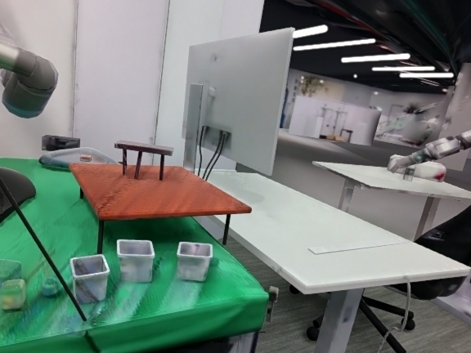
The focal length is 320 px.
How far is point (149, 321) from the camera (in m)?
0.413
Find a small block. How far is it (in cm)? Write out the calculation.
Location: (14, 292)
Edge pixels: (12, 280), (12, 310)
Span in pixels = 310 − 280 = 30 px
Actual span ≈ 3.4 cm
Depth = focal length × actual span ÷ span in pixels = 320 × 3.4 ÷ 30 = 36.3 cm
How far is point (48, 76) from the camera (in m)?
0.935
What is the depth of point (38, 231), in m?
0.583
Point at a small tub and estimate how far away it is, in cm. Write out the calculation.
Location: (195, 260)
Edge pixels: (192, 280), (195, 242)
Span in pixels = √((195 − 192)² + (280 − 242)²) = 38 px
Actual span ≈ 6.0 cm
Depth = focal length × actual span ÷ span in pixels = 320 × 6.0 ÷ 38 = 50.5 cm
